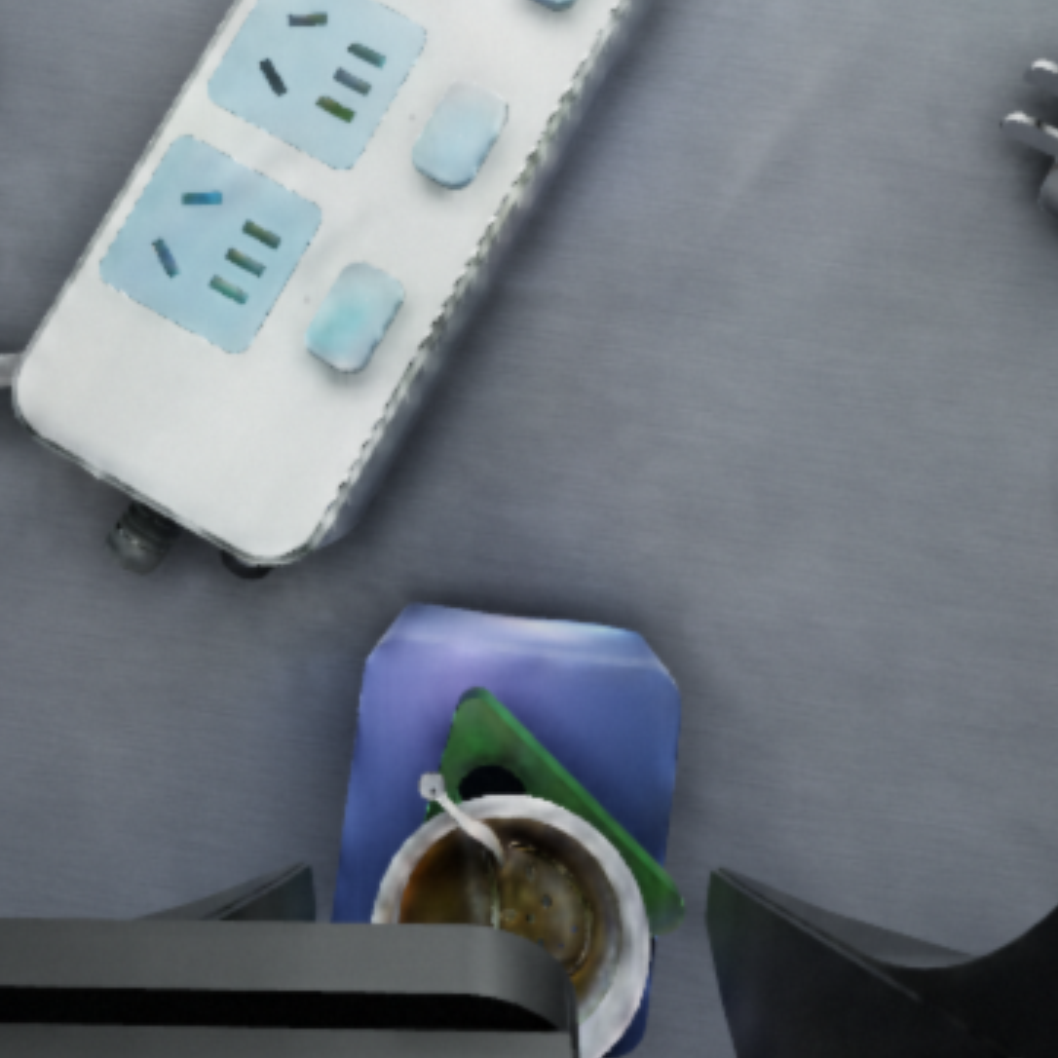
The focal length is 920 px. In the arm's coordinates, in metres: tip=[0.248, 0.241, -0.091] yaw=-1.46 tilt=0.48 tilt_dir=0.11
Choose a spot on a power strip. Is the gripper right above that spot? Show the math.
Power strip: pixel (273, 401)
Going straight down, the gripper lands at: (510, 873)
Offset right in the picture ~ -0.046 m
Offset up in the picture ~ 0.081 m
Picture right, in the arm's axes = (cos(yaw), sin(yaw)) = (cos(-1.46), sin(-1.46)) = (0.111, -0.994)
Picture up, in the arm's axes = (-sin(yaw), cos(yaw)) = (0.994, 0.111)
Move = offset right * picture right + offset up * picture up = -0.046 * (0.111, -0.994) + 0.081 * (0.994, 0.111) = (0.075, 0.055) m
New position = tip + move = (0.248, 0.241) + (0.075, 0.055) = (0.323, 0.296) m
Distance to move = sqrt(0.075**2 + 0.055**2) = 0.093 m
Lined up (within 0.02 m)? 0.093 >= 0.02, so no
